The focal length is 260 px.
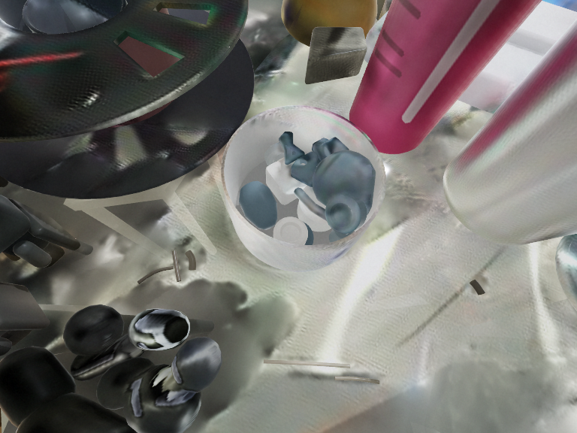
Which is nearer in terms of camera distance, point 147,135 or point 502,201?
point 502,201

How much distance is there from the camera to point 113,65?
0.420ft

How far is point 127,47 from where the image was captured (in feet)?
0.470

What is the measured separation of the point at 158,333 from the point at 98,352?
0.027 m

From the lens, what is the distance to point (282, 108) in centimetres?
13.9

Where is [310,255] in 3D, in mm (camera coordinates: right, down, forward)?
(10, 18, 121)

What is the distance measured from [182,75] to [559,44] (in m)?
0.162

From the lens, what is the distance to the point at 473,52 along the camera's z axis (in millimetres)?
116

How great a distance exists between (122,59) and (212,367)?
155 mm

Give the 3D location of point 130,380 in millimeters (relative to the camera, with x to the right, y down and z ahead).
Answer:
(-66, 69, 110)

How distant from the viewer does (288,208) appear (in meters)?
0.165

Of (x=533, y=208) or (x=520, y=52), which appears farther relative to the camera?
(x=520, y=52)

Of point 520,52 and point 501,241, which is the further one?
point 520,52

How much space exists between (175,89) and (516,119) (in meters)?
0.158

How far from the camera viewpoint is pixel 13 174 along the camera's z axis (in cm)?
16.2

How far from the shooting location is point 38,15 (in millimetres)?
159

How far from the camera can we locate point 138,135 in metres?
0.179
